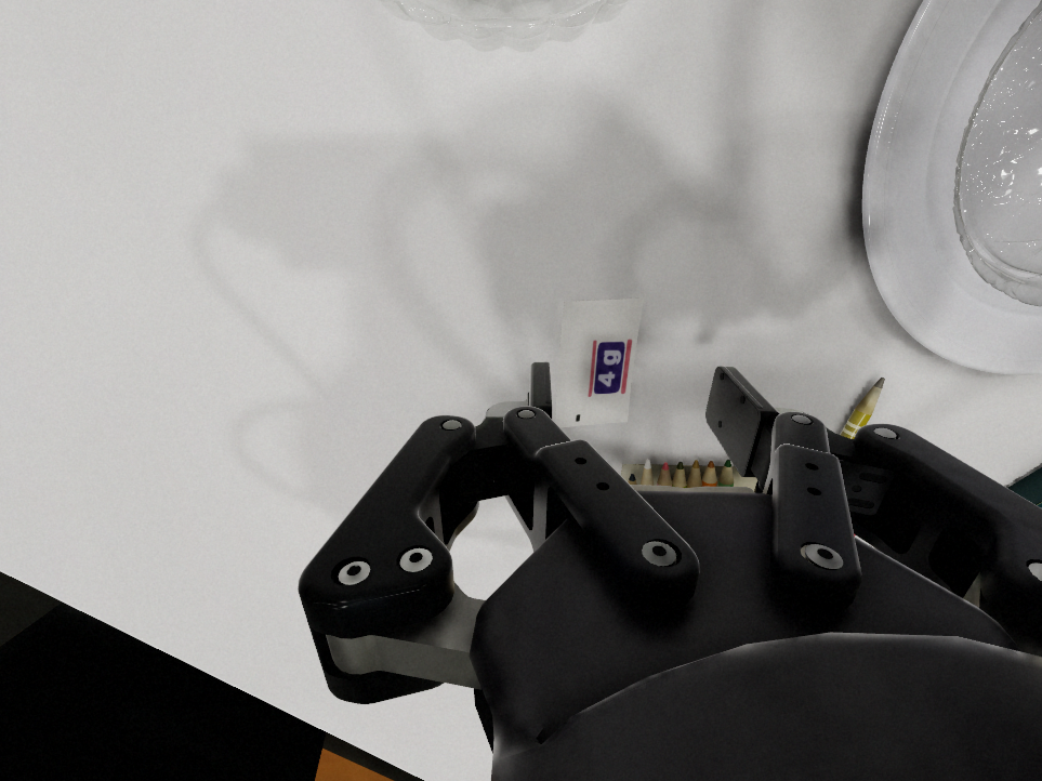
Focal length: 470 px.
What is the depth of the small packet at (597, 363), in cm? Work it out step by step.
True size ≈ 5.9 cm
Endpoints: (592, 425), (603, 299)
Size in the image = √((603 − 592)² + (425 − 299)²) = 126 px
Depth = focal length × true size / size in the image = 470 × 5.9 / 126 = 22.0 cm
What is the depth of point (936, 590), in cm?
7.6
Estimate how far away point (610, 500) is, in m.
0.084
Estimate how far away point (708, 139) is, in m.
0.170
